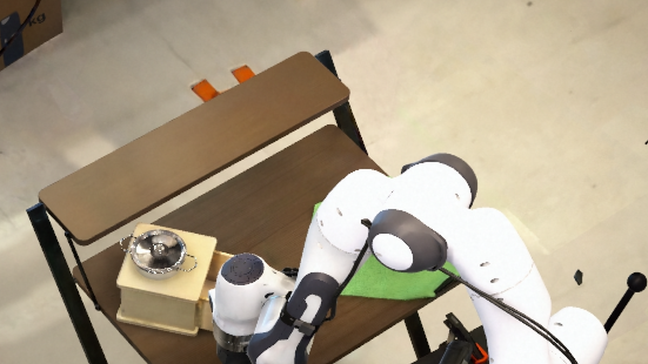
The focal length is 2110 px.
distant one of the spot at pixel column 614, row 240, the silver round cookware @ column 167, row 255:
The spot at pixel column 614, row 240.
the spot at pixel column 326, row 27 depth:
17.5 feet.
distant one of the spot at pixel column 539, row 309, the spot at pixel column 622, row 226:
The spot at pixel column 622, row 226.
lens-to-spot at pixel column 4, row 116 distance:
16.7 feet.
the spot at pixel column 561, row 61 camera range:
17.4 feet.
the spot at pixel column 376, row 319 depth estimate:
12.6 feet.
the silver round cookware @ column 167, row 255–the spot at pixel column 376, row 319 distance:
1.3 feet.
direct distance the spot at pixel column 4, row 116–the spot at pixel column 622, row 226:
4.9 feet.
